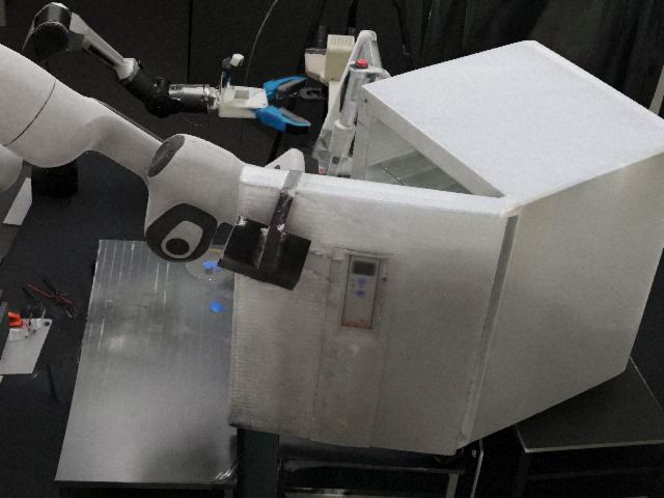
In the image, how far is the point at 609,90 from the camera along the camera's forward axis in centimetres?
175.1

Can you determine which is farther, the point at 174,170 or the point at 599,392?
the point at 599,392

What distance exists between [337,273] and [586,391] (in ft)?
1.937

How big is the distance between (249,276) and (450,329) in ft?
0.927

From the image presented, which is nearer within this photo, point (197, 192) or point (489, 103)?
point (197, 192)

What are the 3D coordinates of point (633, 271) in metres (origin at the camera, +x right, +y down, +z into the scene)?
(0.443, 0.033, 1.757)

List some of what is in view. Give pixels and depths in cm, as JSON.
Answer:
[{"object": "black block", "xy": [242, 255], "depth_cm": 146.4}, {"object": "pipette", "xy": [353, 84], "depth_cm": 194.3}, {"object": "incubator", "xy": [521, 282], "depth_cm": 159.2}]

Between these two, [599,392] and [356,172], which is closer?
[356,172]

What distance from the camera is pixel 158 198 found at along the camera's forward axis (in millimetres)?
1598

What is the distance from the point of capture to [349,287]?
1.562 meters

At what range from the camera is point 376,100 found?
66.32 inches

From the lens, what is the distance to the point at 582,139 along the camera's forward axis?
5.354 feet

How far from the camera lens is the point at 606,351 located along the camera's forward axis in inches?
72.54

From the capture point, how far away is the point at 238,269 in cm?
149.2

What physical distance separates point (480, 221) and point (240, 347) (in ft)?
1.275

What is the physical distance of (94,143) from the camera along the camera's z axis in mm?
1618

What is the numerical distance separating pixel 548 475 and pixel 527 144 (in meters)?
0.557

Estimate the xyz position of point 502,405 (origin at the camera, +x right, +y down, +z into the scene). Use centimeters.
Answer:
(24.9, 22.8, 174.6)
